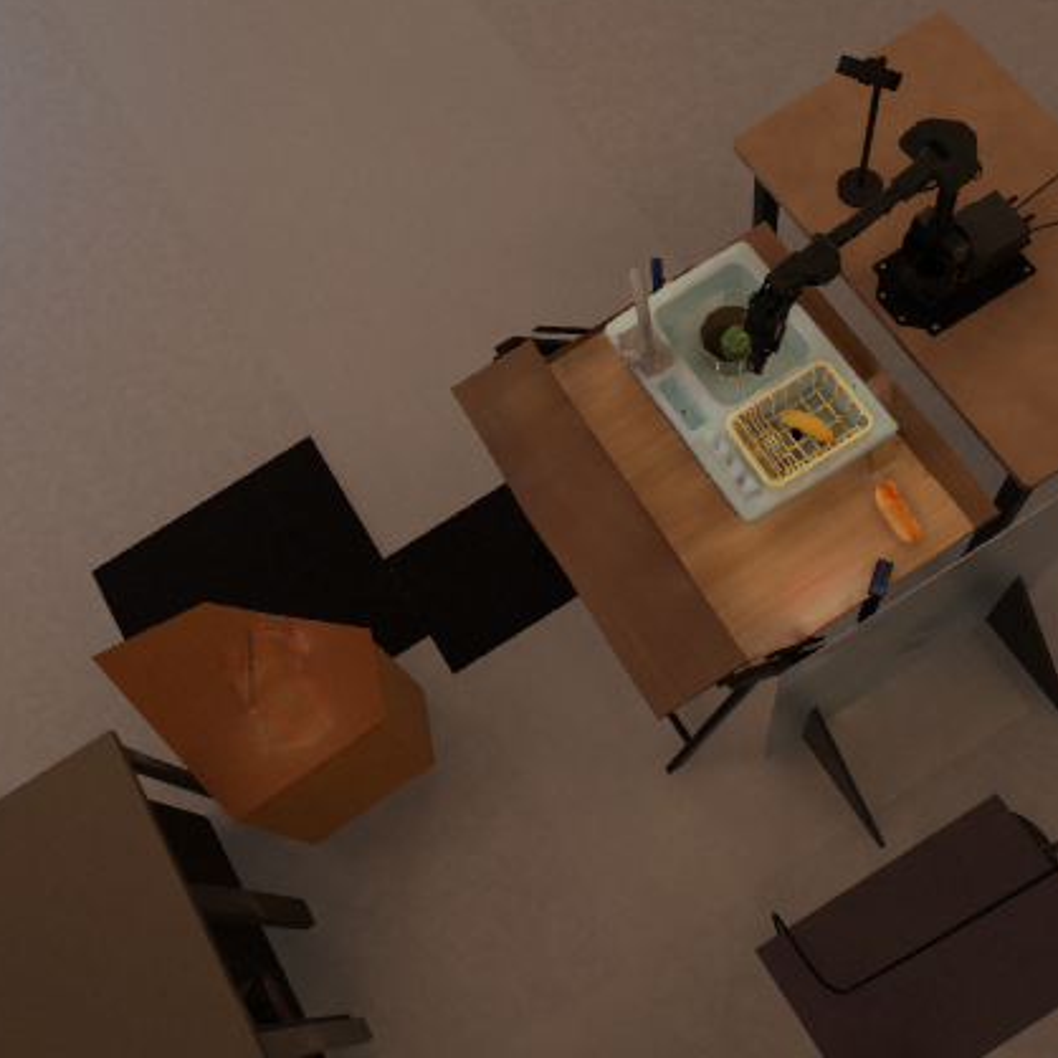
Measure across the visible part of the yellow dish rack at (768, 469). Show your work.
Physical size ≈ 18.8 cm
Edges: (744, 457), (852, 390)
Size in pixels = √((852 - 744)² + (457 - 390)²) = 127 px
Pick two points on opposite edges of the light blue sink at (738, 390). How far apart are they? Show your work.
Physical size ≈ 27.0 cm
Edges: (678, 435), (819, 330)
Size in pixels = √((819 - 678)² + (435 - 330)²) = 176 px
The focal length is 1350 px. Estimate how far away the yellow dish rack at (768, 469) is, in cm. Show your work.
Depth = focal length · physical size / size in pixels = 1350 · 18.8 / 127 = 199.8 cm
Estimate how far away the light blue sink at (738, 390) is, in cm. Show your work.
Depth = focal length · physical size / size in pixels = 1350 · 27.0 / 176 = 207.1 cm
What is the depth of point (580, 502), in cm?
202.5
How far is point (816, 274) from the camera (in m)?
1.804
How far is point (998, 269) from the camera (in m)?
2.184
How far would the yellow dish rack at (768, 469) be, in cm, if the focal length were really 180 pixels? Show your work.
Depth = focal length · physical size / size in pixels = 180 · 18.8 / 127 = 26.6 cm
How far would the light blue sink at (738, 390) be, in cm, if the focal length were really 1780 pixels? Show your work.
Depth = focal length · physical size / size in pixels = 1780 · 27.0 / 176 = 273.1 cm
